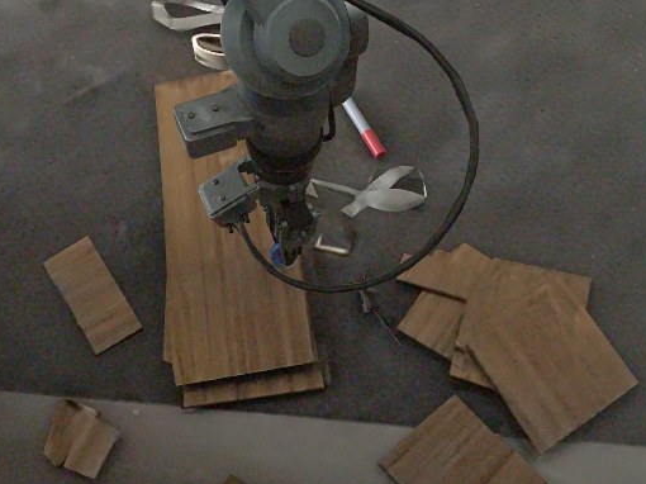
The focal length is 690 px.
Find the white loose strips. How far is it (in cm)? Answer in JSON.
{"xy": [412, 202], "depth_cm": 87.6}
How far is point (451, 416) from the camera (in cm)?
73.2
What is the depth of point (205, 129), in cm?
53.9
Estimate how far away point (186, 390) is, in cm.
74.8
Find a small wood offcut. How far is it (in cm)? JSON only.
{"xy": [86, 452], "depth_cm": 71.5}
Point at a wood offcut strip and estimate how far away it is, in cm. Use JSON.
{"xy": [91, 308], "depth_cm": 81.8}
